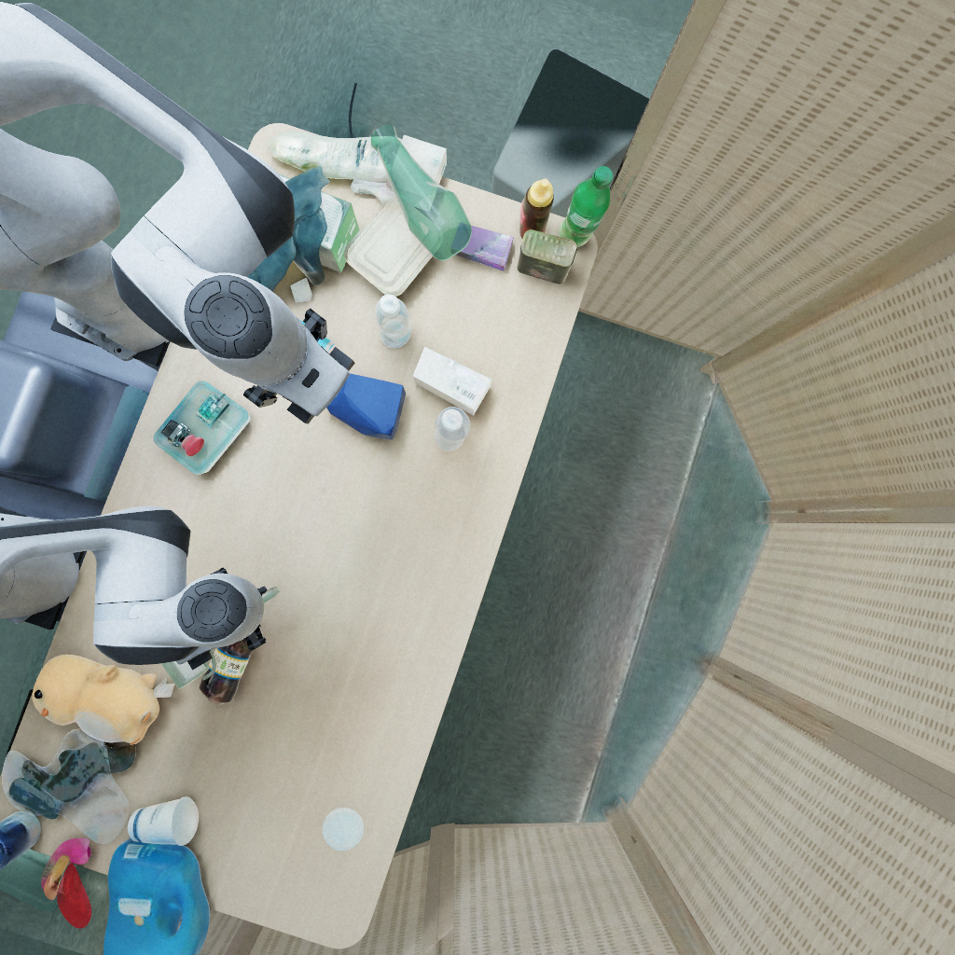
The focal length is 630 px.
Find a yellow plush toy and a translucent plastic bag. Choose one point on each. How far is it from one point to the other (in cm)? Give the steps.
Yellow plush toy: pixel (96, 691), depth: about 102.0 cm
Translucent plastic bag: pixel (92, 784), depth: about 106.2 cm
Offset in the image plane: about 17.5 cm
Depth offset = 106.2 - 102.0 = 4.2 cm
Total distance = sqrt(offset in the image plane^2 + depth offset^2) = sqrt(17.5^2 + 4.2^2) = 18.0 cm
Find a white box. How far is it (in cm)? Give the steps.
Pixel: (435, 365)
Edges: (416, 364), (483, 398)
Apparent span = sqrt((483 - 416)^2 + (398 - 364)^2) = 75 px
Real span: about 13.3 cm
Distance from the camera = focal length * real span / apparent span = 630 * 13.3 / 75 = 111.7 cm
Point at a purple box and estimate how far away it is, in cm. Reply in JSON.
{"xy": [489, 246], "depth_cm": 117.4}
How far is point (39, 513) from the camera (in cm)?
146.4
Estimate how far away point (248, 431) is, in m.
1.151
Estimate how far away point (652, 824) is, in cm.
160.5
